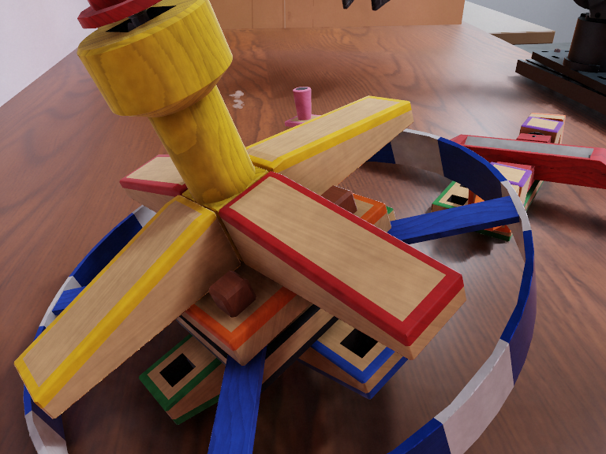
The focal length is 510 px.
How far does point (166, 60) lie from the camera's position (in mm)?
174

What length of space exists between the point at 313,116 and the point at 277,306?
37.1cm

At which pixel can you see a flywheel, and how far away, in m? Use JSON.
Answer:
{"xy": [460, 422], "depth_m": 0.170}

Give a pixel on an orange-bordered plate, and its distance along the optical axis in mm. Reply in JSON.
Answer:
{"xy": [236, 311], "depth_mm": 208}

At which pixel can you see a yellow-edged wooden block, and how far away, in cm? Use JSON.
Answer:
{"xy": [57, 364], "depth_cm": 19.5}

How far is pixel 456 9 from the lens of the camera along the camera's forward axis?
1.159 metres

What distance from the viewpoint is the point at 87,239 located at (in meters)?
0.397

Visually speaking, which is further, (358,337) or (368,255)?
(358,337)

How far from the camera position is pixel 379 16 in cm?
115.1

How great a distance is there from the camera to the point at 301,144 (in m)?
0.244

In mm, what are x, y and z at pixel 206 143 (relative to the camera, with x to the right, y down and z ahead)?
(-38, -33, 205)

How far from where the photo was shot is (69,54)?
928mm

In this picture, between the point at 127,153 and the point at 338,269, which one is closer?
the point at 338,269

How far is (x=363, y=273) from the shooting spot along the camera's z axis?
0.177 meters

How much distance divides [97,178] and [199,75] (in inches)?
13.60

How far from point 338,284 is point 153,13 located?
12.6cm

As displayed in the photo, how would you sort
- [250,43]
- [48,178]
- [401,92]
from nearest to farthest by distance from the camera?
[48,178] → [401,92] → [250,43]

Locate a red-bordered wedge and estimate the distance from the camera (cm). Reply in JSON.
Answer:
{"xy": [318, 271], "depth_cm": 18.1}

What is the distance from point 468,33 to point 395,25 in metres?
0.166

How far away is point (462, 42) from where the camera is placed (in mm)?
1007

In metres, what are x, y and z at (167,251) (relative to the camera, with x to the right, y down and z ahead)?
(-0.055, 0.010, 0.208)
